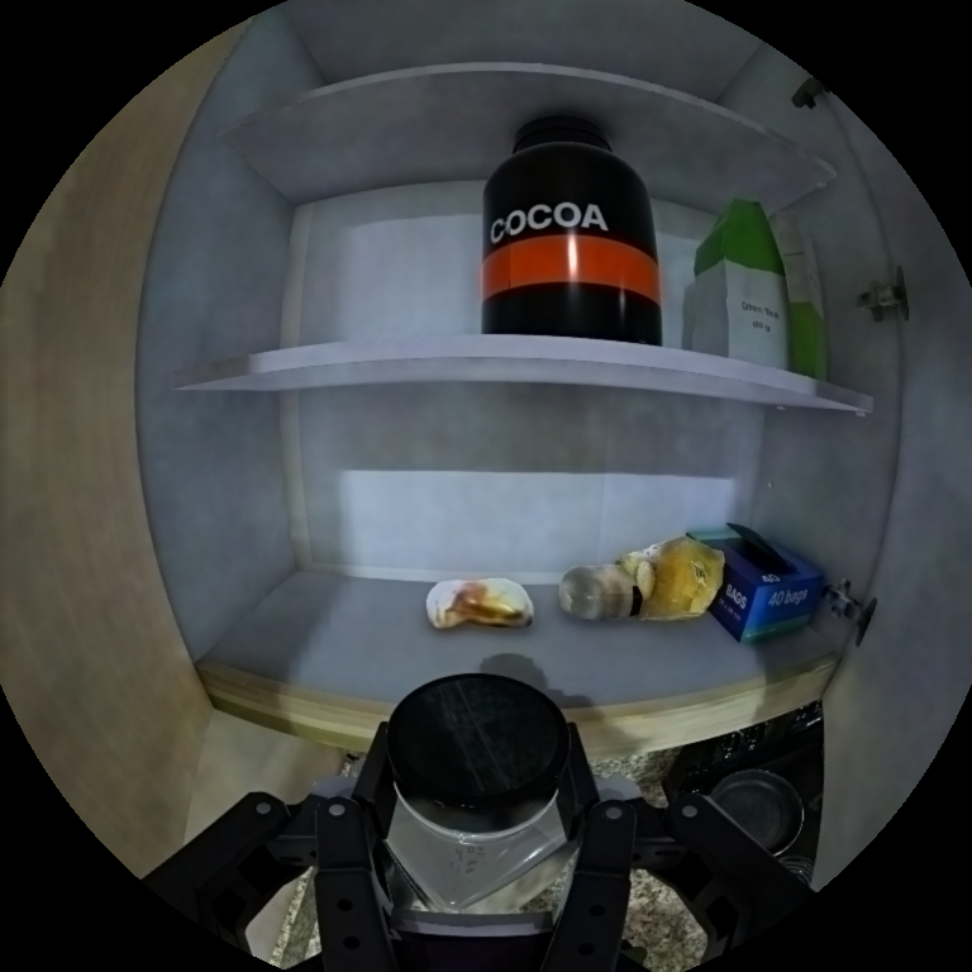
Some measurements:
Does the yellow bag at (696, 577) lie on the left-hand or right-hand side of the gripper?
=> right
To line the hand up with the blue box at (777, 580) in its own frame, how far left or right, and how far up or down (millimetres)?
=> right 357, down 37
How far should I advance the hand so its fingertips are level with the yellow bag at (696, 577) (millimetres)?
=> 253
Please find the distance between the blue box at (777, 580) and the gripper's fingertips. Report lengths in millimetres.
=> 422
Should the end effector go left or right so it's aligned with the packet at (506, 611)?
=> right
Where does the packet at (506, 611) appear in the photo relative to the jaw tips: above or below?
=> above
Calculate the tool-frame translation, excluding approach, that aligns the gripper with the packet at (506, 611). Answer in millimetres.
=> right 27, down 73
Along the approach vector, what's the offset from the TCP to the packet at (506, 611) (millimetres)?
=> 296
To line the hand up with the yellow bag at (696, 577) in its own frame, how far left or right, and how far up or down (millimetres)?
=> right 246, down 30
